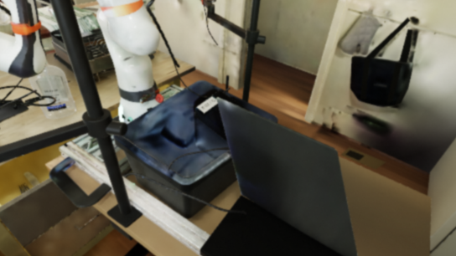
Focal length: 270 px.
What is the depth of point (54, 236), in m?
1.147
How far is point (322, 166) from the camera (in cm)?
44.7
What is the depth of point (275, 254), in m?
0.511
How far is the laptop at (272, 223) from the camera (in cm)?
53.2
